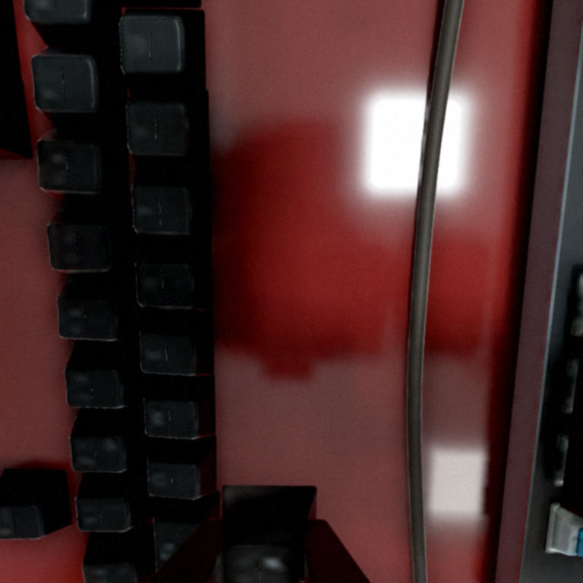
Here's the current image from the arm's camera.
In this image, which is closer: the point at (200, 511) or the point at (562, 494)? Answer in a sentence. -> Looking at the point at (200, 511) and the point at (562, 494), what sits nearer the lens is the point at (562, 494).
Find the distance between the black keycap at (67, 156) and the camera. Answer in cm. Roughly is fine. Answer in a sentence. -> The depth of the black keycap at (67, 156) is 13 centimeters.
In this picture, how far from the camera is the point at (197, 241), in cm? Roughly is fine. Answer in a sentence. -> The point at (197, 241) has a depth from the camera of 14 centimeters.
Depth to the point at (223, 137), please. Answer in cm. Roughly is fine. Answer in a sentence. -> Measured from the camera, the point at (223, 137) is 13 centimeters away.
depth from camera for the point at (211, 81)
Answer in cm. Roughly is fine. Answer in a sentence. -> Looking through the camera, the point at (211, 81) is about 13 centimeters away.
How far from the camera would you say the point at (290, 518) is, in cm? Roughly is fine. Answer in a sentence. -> The point at (290, 518) is at a depth of 10 centimeters.
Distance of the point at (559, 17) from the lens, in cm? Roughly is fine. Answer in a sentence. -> The estimated depth of the point at (559, 17) from the camera is 12 centimeters.
